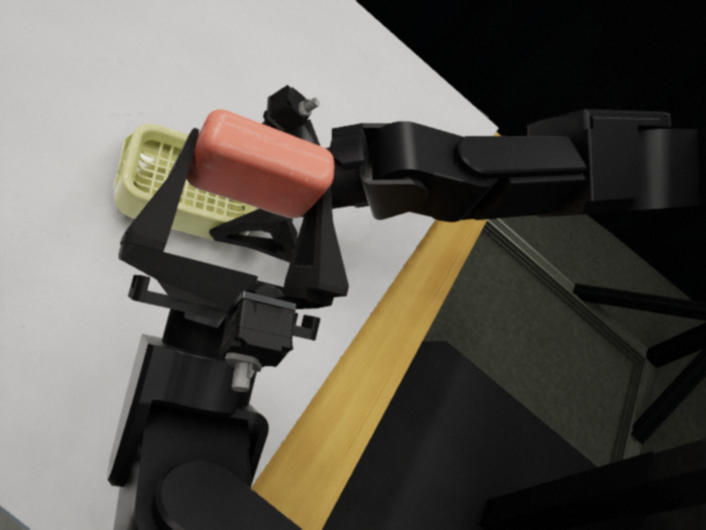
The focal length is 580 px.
Of the two, the surface at column 44, row 25 and the soap bar at column 260, row 178, the one nearest the camera is the soap bar at column 260, row 178.
Of the two, the soap dish at column 153, row 136 and the surface at column 257, row 27, the one nearest the camera is the soap dish at column 153, row 136.
Of the two, the surface at column 594, row 328 and the surface at column 566, row 192, the one nearest the camera is the surface at column 566, row 192.
Of the two, the surface at column 580, row 104 and the surface at column 102, row 106, the one nearest the camera is the surface at column 102, row 106.
The surface at column 551, row 239 sits 199.2 cm from the camera.
The actual distance between the soap dish at column 153, row 136 and the soap bar at column 260, row 178 is close to 25.6 cm.
